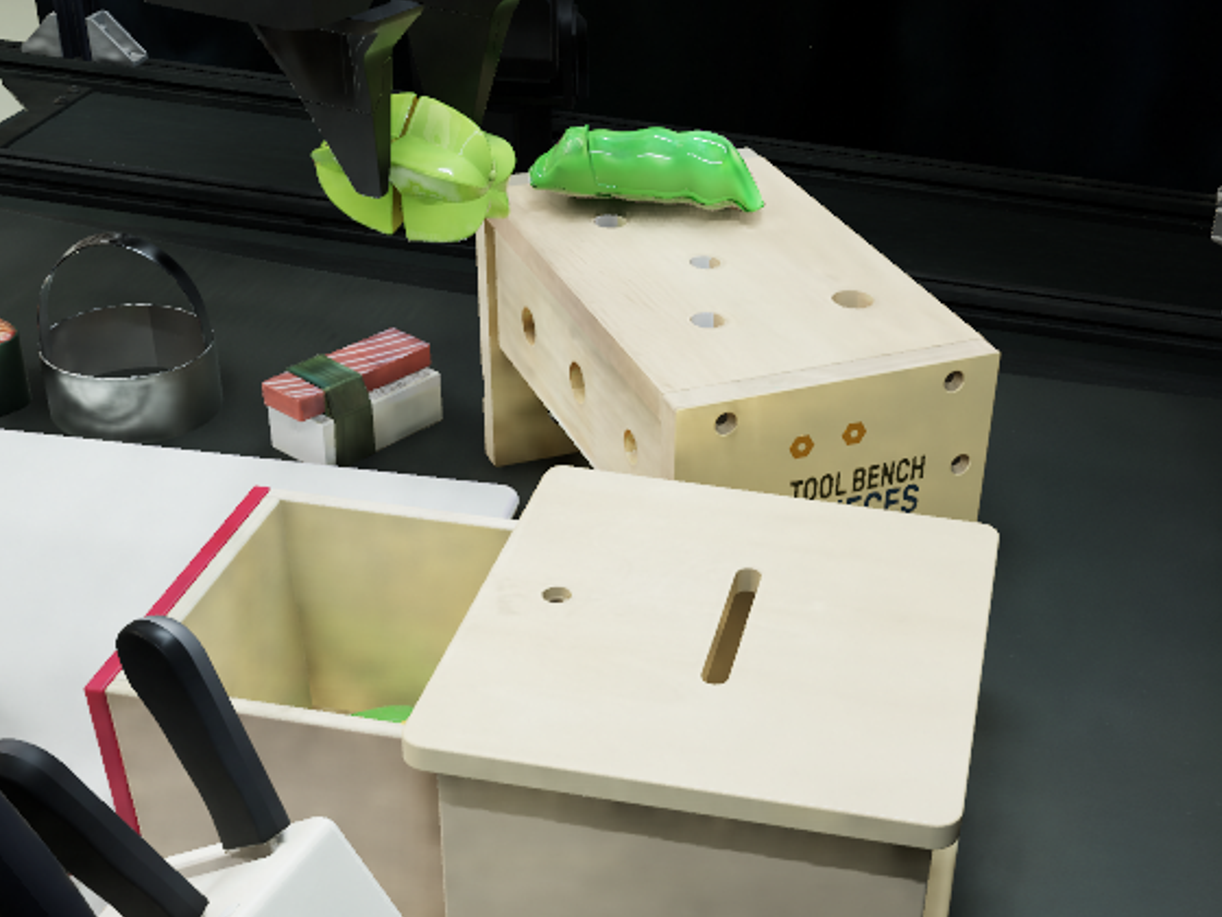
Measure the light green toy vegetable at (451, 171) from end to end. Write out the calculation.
Real size ≈ 4.4 cm
Edge pixels: (447, 241), (455, 109)
Size in pixels = sqrt((455 - 447)^2 + (241 - 109)^2) = 132 px
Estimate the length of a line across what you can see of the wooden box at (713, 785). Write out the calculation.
Real size ≈ 14.8 cm
Edge pixels: (401, 742), (962, 820)
Size in pixels = sqrt((962 - 401)^2 + (820 - 742)^2) = 566 px
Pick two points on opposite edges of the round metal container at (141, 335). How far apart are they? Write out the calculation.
Real size ≈ 7.7 cm
Edge pixels: (39, 349), (211, 326)
Size in pixels = sqrt((211 - 39)^2 + (349 - 326)^2) = 174 px
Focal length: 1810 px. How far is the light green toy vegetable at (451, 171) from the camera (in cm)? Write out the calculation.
Depth = focal length * real size / size in pixels = 1810 * 4.4 / 132 = 60.3 cm
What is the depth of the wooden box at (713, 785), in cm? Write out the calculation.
Depth = focal length * real size / size in pixels = 1810 * 14.8 / 566 = 47.3 cm
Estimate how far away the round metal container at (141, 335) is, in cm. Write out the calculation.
Depth = focal length * real size / size in pixels = 1810 * 7.7 / 174 = 80.1 cm
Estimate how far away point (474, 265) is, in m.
0.98
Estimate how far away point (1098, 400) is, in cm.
90.2
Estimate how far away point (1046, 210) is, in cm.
109.6
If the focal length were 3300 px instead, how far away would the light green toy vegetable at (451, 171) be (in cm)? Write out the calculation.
Depth = focal length * real size / size in pixels = 3300 * 4.4 / 132 = 110.0 cm
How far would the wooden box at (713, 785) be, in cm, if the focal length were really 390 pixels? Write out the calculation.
Depth = focal length * real size / size in pixels = 390 * 14.8 / 566 = 10.2 cm
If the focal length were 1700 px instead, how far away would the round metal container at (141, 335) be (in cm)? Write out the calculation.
Depth = focal length * real size / size in pixels = 1700 * 7.7 / 174 = 75.2 cm
